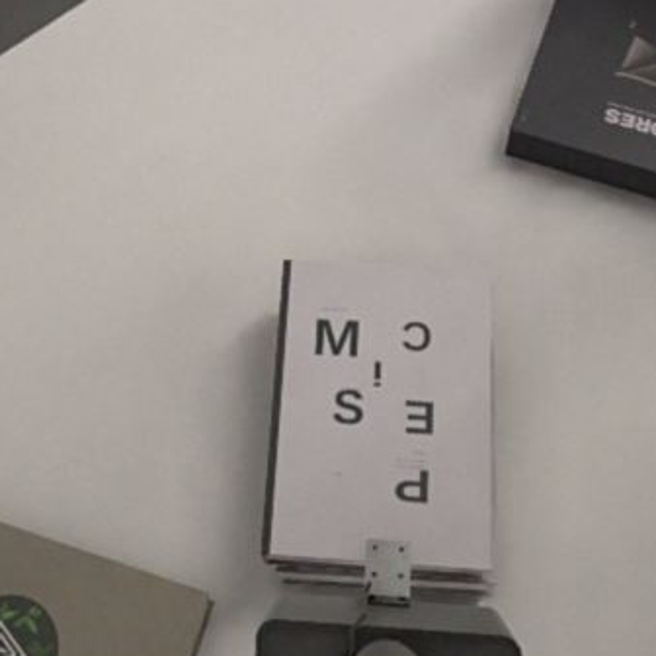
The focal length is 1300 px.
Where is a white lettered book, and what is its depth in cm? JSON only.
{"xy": [364, 350], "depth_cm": 92.9}
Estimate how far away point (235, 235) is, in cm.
106.9
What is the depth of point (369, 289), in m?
0.950
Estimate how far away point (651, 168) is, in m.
1.014
